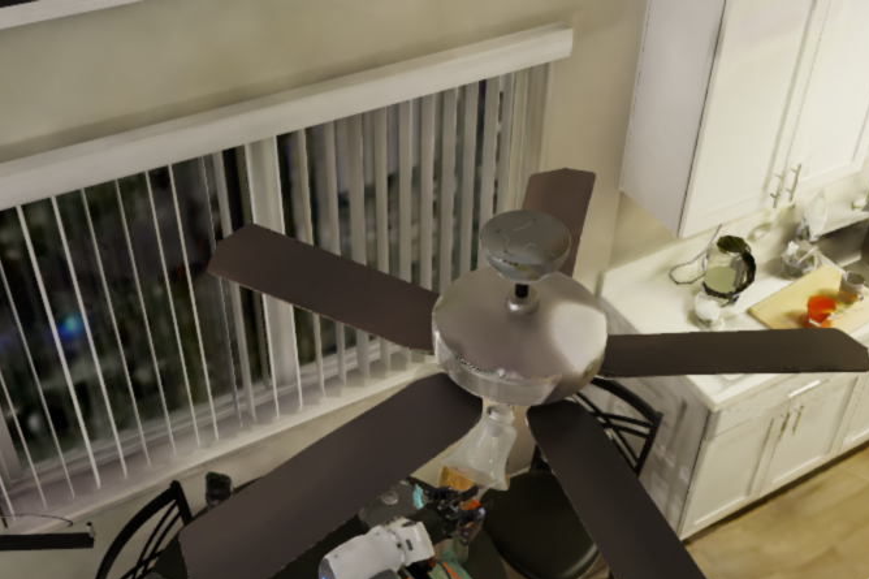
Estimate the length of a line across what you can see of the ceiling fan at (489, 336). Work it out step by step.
Actual size ≈ 28.3 cm
Edge pixels: (435, 302), (578, 391)
Size in the image = √((578 − 435)² + (391 − 302)²) = 168 px
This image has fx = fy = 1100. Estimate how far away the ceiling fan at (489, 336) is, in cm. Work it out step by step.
Distance from the camera = focal length × actual size ÷ size in the image = 1100 × 28.3 ÷ 168 = 185.3 cm
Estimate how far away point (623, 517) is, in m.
1.67
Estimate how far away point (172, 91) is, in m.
2.59
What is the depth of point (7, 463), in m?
3.13
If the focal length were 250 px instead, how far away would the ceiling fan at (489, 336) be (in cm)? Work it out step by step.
Distance from the camera = focal length × actual size ÷ size in the image = 250 × 28.3 ÷ 168 = 42.1 cm
